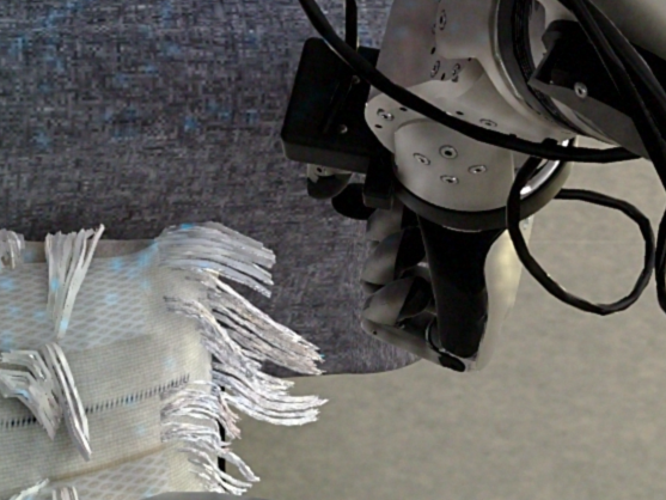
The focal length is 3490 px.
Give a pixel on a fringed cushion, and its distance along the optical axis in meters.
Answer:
(98,361), 1.233 meters

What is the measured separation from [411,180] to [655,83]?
23.4 cm

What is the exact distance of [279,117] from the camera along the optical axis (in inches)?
50.40

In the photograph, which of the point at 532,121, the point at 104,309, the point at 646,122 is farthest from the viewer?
the point at 104,309

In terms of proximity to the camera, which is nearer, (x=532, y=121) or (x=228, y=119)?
(x=532, y=121)

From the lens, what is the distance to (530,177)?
1025 mm

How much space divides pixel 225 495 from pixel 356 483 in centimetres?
63.1

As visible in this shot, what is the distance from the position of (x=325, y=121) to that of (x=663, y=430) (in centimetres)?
66.0

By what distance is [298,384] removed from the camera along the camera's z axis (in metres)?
1.731

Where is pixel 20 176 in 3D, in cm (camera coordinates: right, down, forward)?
(-11.4, -2.7, 128.1)

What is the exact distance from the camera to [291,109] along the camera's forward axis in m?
1.083

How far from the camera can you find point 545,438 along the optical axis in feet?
5.583

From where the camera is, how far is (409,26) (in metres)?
1.035

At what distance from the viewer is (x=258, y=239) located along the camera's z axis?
1323 millimetres

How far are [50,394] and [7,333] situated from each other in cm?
2.9

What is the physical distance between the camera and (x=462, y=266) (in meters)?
1.111

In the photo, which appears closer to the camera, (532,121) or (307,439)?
(532,121)

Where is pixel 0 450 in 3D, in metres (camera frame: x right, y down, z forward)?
(-0.116, 0.070, 1.221)
